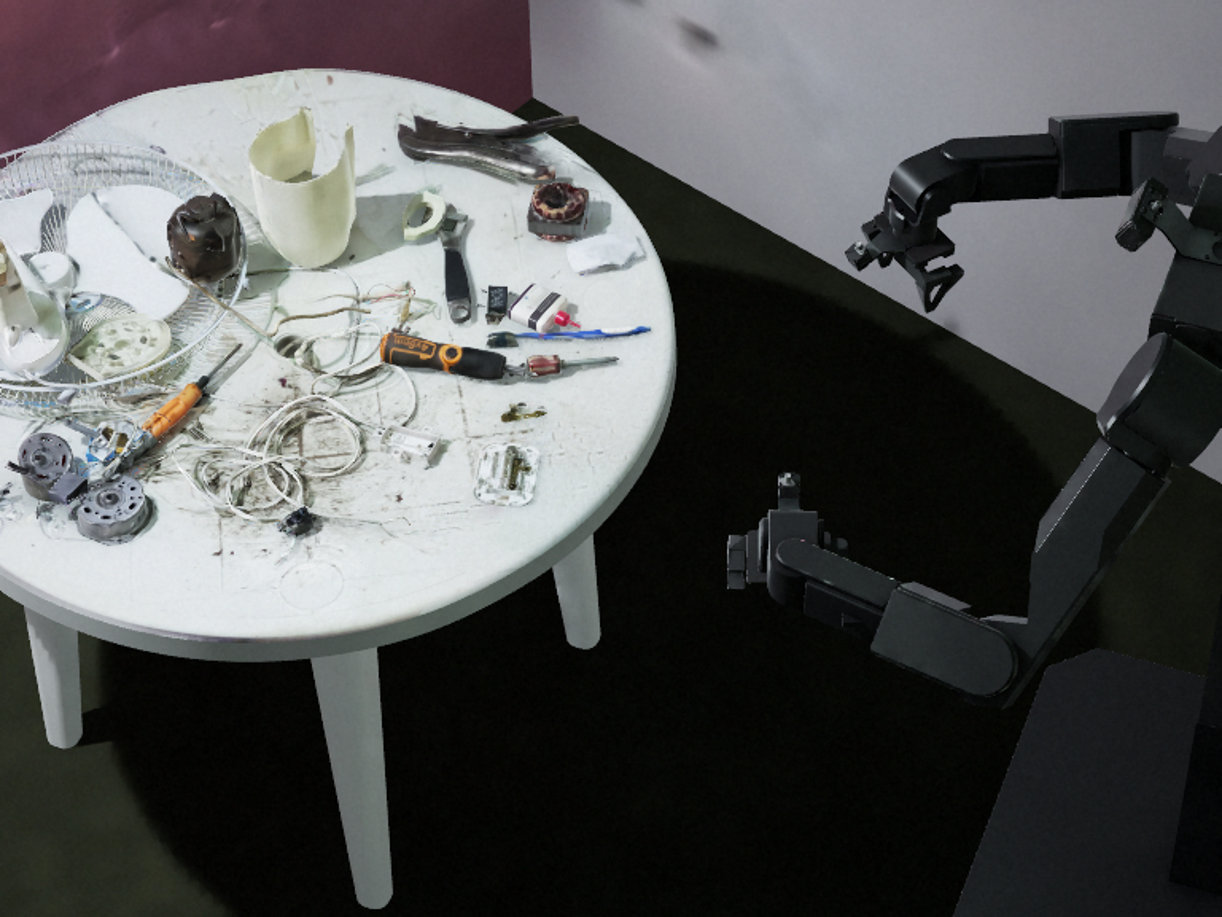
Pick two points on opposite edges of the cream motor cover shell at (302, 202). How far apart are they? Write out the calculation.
Real size ≈ 22.5 cm
Edge pixels: (300, 107), (304, 267)
Size in the image = √((304 − 300)² + (267 − 107)²) = 160 px
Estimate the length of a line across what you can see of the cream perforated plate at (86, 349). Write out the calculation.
Real size ≈ 15.0 cm
Edge pixels: (71, 361), (170, 328)
Size in the image = √((170 − 71)² + (361 − 328)²) = 104 px
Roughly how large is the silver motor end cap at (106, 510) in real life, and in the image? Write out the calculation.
Real size ≈ 9.9 cm
Edge pixels: (78, 510), (152, 510)
Size in the image = 152 − 78 = 74 px
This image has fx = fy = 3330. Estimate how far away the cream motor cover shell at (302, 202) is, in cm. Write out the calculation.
Depth = focal length × real size / size in the image = 3330 × 22.5 / 160 = 468.3 cm
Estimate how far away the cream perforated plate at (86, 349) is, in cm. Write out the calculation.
Depth = focal length × real size / size in the image = 3330 × 15.0 / 104 = 480.3 cm
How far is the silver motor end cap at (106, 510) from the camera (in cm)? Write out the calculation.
Depth = focal length × real size / size in the image = 3330 × 9.9 / 74 = 445.5 cm
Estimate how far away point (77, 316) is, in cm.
462.5
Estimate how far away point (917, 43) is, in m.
5.323
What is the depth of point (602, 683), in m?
5.180
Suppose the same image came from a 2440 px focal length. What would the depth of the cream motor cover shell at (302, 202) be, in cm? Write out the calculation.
Depth = focal length × real size / size in the image = 2440 × 22.5 / 160 = 343.1 cm
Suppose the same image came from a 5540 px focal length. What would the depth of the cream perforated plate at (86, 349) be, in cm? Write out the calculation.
Depth = focal length × real size / size in the image = 5540 × 15.0 / 104 = 799.0 cm
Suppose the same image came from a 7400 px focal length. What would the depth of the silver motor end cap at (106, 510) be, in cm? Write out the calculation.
Depth = focal length × real size / size in the image = 7400 × 9.9 / 74 = 990.0 cm
